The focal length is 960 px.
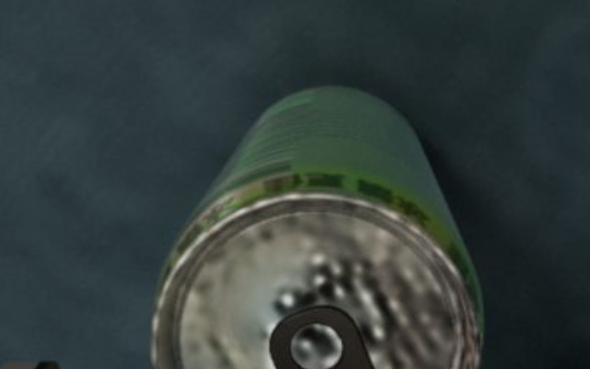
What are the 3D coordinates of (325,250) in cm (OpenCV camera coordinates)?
(0.5, 1.1, 15.6)

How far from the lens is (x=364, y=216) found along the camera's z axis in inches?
6.13

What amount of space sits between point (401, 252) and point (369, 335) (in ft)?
0.050

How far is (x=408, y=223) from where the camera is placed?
0.491ft

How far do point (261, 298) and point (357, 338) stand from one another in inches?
0.68

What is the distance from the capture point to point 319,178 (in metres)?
0.158

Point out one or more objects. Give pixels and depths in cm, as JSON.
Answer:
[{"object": "green drink can", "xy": [327, 237], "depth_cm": 15.6}]

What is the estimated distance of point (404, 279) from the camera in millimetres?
156

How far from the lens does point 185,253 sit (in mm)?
153

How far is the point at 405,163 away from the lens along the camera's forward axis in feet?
0.620

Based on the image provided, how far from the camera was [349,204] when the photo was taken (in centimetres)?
15.6

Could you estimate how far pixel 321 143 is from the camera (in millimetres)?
181

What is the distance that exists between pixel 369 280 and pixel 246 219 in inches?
0.89

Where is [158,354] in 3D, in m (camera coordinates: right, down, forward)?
(-0.022, 0.028, 0.157)
